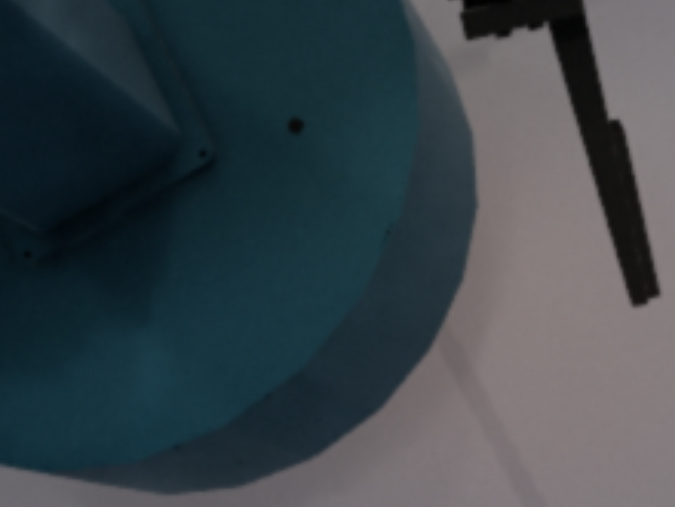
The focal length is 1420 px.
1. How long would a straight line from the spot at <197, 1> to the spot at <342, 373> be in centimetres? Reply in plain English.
The distance from the spot at <197, 1> to the spot at <342, 373> is 32.3 cm.
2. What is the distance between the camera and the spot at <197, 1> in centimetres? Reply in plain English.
From where the picture was taken, the spot at <197, 1> is about 118.9 cm away.
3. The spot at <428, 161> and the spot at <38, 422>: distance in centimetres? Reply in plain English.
The actual distance between the spot at <428, 161> and the spot at <38, 422> is close to 36.6 cm.
